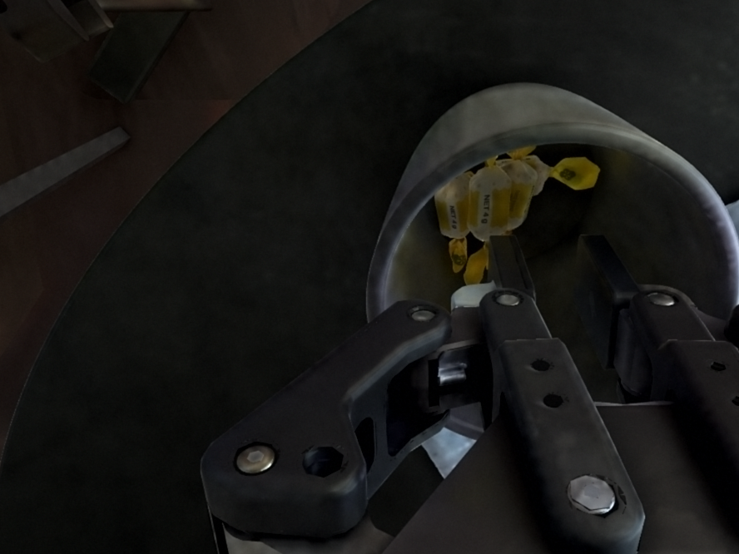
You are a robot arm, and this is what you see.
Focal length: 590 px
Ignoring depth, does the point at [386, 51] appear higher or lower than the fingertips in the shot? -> higher
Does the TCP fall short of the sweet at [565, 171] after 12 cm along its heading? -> no
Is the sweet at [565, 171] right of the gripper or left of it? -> right
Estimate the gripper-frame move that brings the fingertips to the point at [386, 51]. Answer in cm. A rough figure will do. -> left 5, up 5, forward 7
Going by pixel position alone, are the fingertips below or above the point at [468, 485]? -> above
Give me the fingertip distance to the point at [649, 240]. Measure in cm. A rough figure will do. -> 4
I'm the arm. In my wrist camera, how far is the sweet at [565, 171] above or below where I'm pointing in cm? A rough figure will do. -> up 1
